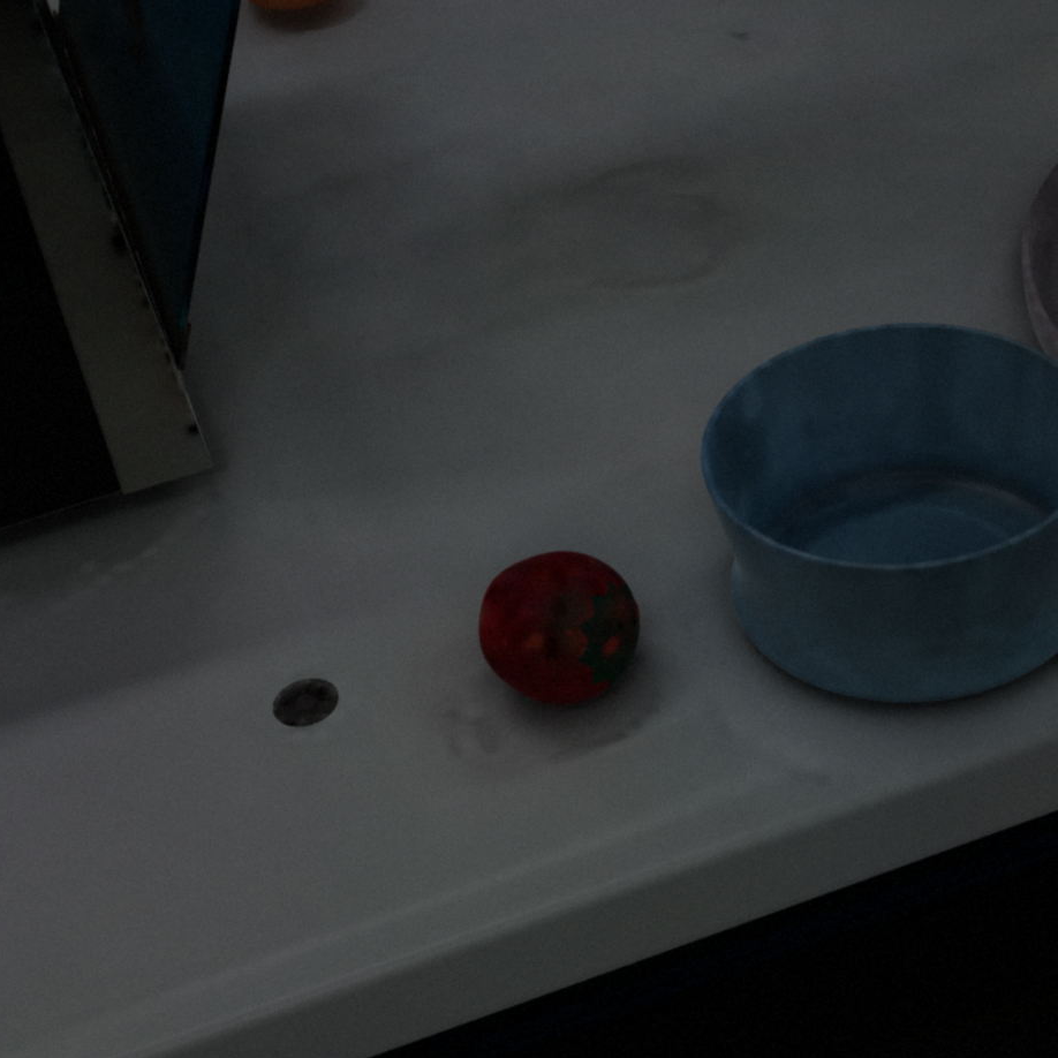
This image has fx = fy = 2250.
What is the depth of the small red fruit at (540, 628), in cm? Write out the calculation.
Actual span ≈ 4.7 cm
Opposite edges: (478, 628), (639, 628)
Span in pixels = 639 - 478 = 161 px
Distance from the camera = focal length · actual span / span in pixels = 2250 · 4.7 / 161 = 65.7 cm
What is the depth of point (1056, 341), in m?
0.731
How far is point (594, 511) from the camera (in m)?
0.734
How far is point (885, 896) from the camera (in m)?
1.167
